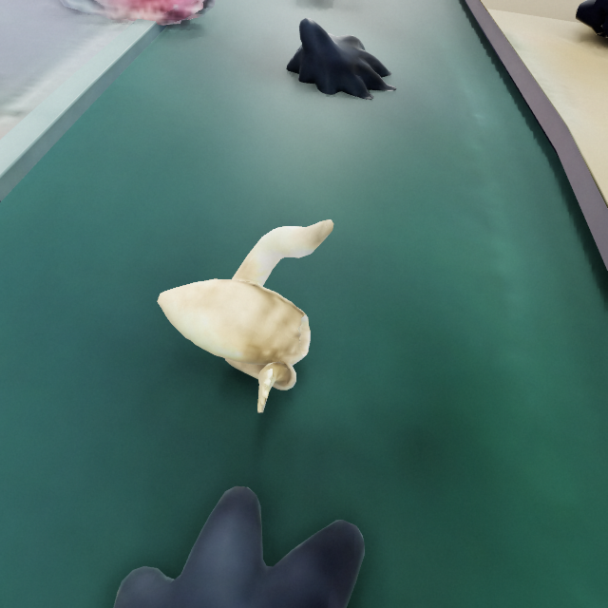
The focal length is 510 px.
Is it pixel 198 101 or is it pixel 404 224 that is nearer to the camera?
pixel 404 224

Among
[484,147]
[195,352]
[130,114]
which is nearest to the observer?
[195,352]

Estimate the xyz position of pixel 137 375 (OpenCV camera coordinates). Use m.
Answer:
(-0.088, 0.038, 0.269)

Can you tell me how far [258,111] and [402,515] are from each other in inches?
16.41

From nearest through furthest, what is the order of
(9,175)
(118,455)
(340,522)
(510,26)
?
1. (340,522)
2. (118,455)
3. (9,175)
4. (510,26)

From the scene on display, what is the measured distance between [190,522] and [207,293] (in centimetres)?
9.9

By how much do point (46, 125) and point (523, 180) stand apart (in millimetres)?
421

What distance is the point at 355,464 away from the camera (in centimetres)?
24.7

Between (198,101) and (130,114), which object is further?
(198,101)

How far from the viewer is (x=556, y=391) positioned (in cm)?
29.4

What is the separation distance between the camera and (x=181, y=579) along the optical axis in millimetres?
170

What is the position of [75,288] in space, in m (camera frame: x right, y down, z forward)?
(-0.139, -0.009, 0.310)

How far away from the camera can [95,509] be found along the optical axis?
21.7cm

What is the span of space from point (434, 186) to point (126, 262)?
269 millimetres

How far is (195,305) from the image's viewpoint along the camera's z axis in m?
0.228

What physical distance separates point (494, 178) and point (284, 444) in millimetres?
344

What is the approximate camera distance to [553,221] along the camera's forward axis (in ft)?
1.407

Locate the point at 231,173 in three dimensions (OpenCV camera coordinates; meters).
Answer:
(-0.061, -0.109, 0.425)

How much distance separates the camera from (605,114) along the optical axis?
19.80 inches

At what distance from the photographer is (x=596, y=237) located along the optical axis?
381mm

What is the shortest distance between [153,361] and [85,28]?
51.7 centimetres

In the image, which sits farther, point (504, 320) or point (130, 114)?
point (130, 114)

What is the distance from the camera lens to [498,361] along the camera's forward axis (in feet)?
1.005
